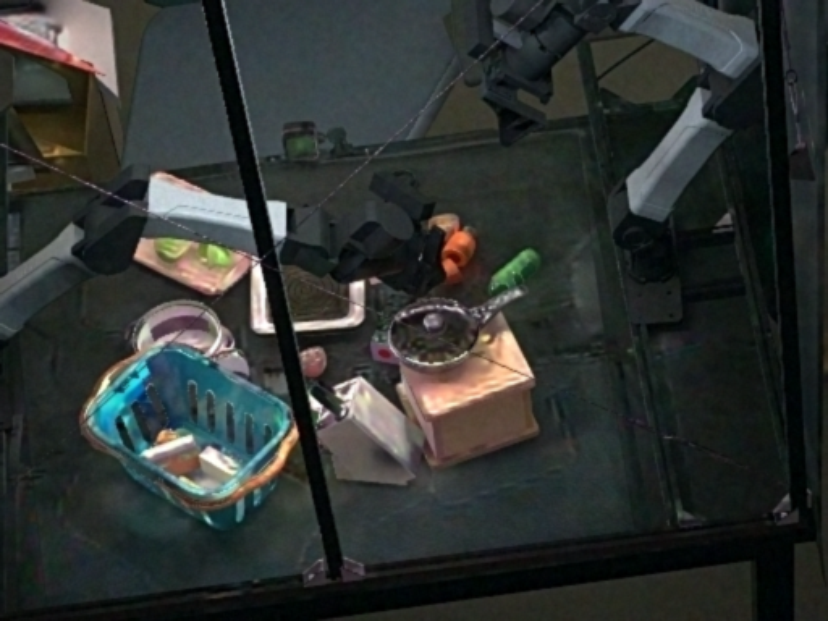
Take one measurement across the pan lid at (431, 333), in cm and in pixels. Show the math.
Real span ≈ 11.3 cm
Opposite edges: (390, 333), (478, 333)
Span in pixels = 478 - 390 = 88 px
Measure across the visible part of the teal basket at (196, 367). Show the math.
Real span ≈ 18.7 cm
Opposite edges: (152, 491), (224, 367)
Span in pixels = √((224 - 152)² + (491 - 367)²) = 143 px
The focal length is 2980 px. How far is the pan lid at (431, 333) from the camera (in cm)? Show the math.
Distance = focal length · real span / span in pixels = 2980 · 11.3 / 88 = 382.7 cm
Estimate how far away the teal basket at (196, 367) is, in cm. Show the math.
Distance = focal length · real span / span in pixels = 2980 · 18.7 / 143 = 389.7 cm
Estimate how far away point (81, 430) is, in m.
3.805
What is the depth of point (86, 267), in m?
3.792
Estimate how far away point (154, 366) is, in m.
3.877
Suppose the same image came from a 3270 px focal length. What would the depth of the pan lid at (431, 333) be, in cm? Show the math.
Distance = focal length · real span / span in pixels = 3270 · 11.3 / 88 = 419.9 cm
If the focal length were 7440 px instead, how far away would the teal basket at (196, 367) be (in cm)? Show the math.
Distance = focal length · real span / span in pixels = 7440 · 18.7 / 143 = 972.9 cm
